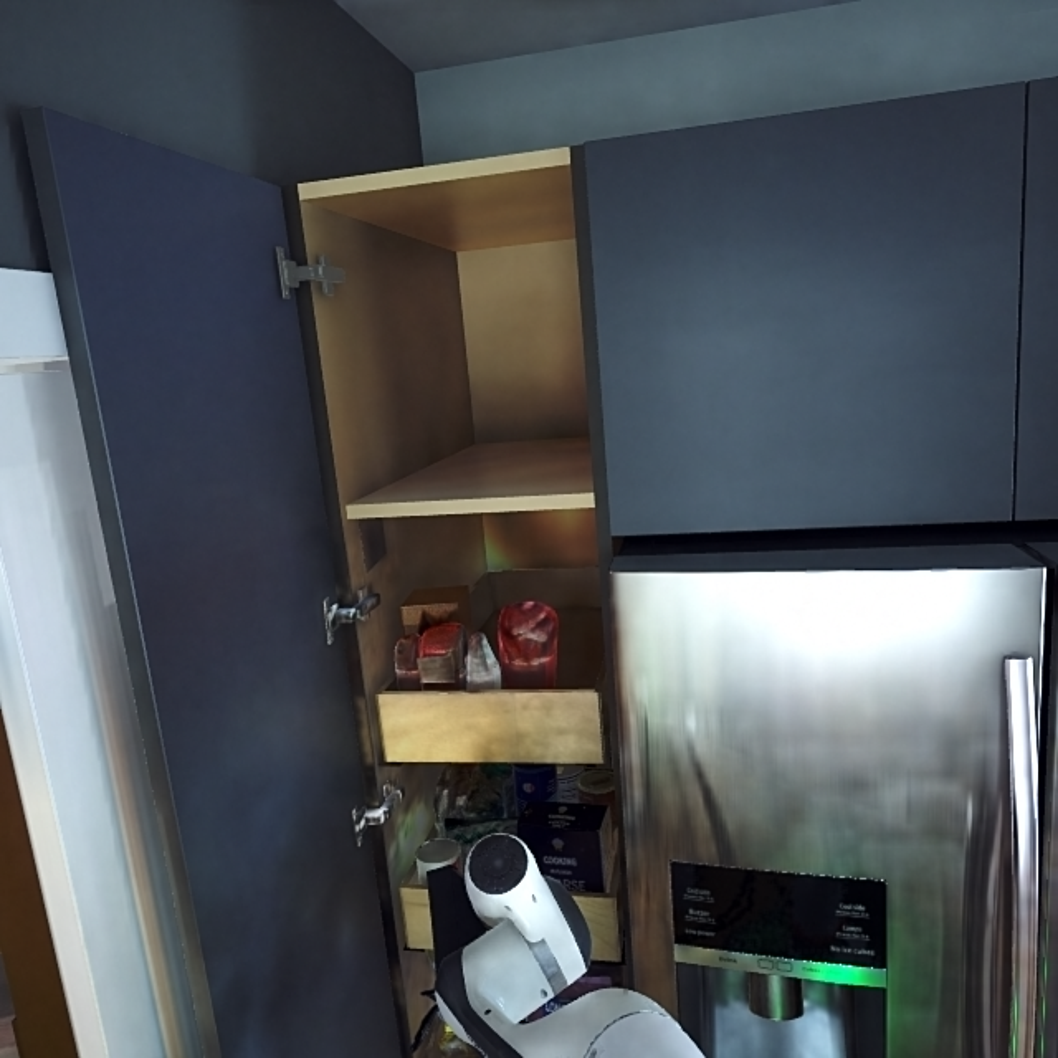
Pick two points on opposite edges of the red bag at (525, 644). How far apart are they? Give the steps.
Actual span ≈ 8.5 cm
Edges: (499, 644), (557, 644)
Span in pixels = 557 - 499 = 58 px
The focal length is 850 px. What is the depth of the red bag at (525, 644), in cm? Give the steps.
Distance = focal length · actual span / span in pixels = 850 · 8.5 / 58 = 124.6 cm
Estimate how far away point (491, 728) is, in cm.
119.4
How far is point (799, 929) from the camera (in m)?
1.006
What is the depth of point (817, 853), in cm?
98.1
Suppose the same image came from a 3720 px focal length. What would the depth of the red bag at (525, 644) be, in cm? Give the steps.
Distance = focal length · actual span / span in pixels = 3720 · 8.5 / 58 = 545.2 cm
